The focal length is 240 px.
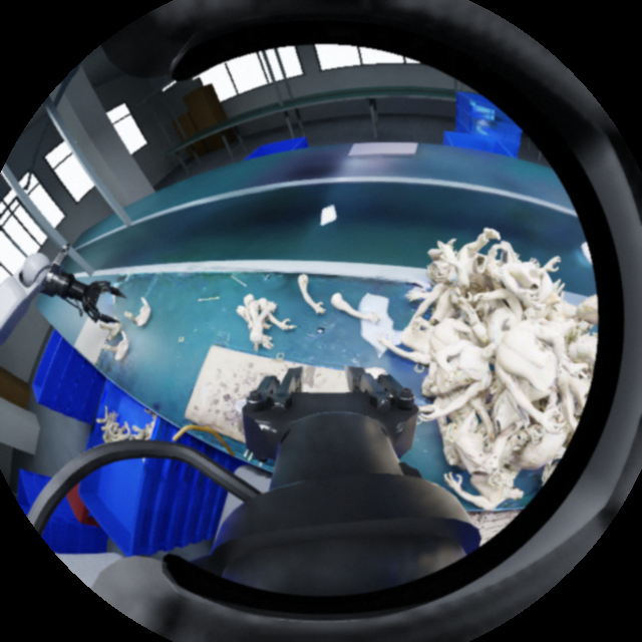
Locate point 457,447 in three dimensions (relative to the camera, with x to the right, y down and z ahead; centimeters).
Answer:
(16.0, 14.9, 22.7)

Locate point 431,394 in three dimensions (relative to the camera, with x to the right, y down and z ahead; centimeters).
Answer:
(16.4, 10.9, 32.4)

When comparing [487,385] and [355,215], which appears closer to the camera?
[487,385]

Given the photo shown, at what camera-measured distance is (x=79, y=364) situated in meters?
1.053

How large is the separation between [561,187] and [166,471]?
171.9 cm

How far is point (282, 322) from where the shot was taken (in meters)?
0.460

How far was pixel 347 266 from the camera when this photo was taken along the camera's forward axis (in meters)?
0.506

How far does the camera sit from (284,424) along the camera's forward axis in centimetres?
10.0

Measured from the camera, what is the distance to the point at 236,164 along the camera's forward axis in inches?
44.03

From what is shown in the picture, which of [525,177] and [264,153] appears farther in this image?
[264,153]

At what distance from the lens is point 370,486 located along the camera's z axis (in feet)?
0.128

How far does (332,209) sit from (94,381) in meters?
1.873

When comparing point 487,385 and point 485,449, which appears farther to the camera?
point 487,385

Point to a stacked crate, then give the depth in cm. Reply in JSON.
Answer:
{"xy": [205, 486], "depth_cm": 66.5}

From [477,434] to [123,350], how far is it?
0.796m

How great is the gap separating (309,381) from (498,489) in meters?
0.336

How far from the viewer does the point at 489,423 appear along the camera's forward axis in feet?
0.765

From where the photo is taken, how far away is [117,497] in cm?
46.7
